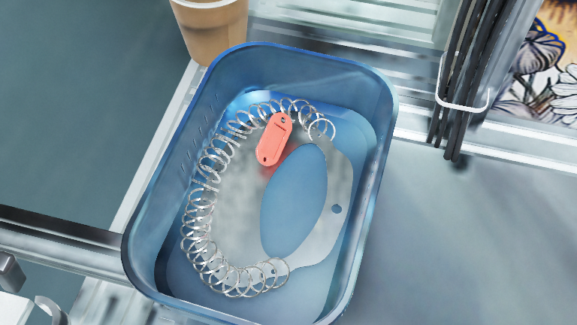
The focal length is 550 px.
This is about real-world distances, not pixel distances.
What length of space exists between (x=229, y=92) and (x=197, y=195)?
0.10 meters

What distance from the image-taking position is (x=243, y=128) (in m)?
0.49

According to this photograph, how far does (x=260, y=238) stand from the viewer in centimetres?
43.4

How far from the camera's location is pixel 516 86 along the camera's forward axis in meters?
0.48

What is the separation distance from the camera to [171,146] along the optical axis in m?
0.41

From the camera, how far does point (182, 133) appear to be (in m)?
0.42

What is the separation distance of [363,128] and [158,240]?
0.20 meters

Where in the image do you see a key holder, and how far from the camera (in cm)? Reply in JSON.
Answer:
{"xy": [225, 202], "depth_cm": 45.1}

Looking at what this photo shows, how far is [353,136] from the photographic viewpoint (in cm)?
49.2

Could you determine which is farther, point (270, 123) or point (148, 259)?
point (270, 123)

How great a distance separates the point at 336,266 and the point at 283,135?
0.12 m

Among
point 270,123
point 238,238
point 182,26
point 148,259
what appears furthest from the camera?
point 182,26

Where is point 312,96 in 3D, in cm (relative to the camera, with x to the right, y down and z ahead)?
(2.2, -6.0, 50.2)

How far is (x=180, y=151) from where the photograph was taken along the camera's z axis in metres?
0.43

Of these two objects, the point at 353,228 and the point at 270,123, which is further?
the point at 270,123

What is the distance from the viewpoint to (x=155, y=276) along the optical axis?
415 mm

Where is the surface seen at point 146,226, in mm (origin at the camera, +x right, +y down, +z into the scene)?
(-103, 46, 395)

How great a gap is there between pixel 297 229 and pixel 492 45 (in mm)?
201
